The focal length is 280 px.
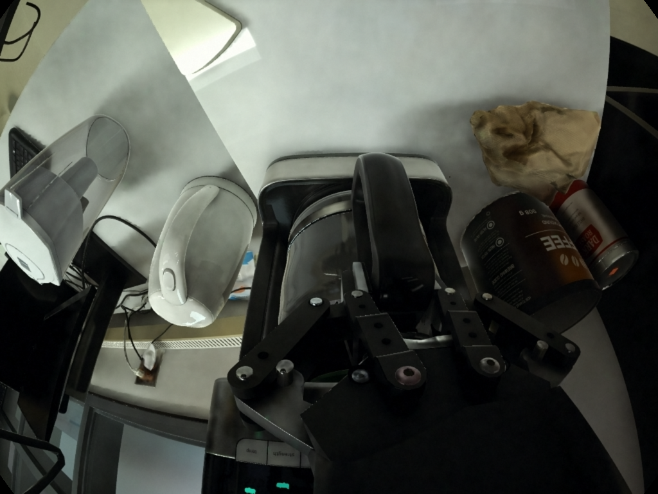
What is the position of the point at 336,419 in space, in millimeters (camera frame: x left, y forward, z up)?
(-2, 63, -45)

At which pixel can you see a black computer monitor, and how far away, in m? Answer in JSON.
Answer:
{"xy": [62, 350], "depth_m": 0.317}

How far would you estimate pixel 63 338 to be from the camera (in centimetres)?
34.7

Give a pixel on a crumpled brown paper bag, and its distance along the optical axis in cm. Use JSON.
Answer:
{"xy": [521, 152], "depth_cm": 21.1}

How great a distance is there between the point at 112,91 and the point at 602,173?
0.778m

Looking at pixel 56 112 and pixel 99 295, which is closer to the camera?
pixel 56 112

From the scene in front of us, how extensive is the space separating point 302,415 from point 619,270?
1.409ft

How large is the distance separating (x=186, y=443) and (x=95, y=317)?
40.6cm

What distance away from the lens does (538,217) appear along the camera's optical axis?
274 millimetres

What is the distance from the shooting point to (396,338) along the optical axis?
8.4 cm

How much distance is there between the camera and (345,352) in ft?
0.542

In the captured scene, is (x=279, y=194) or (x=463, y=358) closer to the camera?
(x=463, y=358)

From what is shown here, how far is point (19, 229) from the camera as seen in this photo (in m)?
0.176

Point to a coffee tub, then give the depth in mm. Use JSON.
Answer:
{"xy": [498, 240], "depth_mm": 295}

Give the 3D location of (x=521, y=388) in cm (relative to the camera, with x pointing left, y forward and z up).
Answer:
(-6.0, 6.3, -4.4)

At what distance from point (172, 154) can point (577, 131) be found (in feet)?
1.876

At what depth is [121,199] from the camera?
0.473 metres

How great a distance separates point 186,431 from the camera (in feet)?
1.669

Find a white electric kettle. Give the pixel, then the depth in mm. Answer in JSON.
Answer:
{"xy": [178, 267], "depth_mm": 292}

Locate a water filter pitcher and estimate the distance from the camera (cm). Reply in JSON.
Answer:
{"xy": [64, 181], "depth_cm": 23.3}

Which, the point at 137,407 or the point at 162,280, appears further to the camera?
the point at 137,407

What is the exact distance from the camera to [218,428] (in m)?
0.116
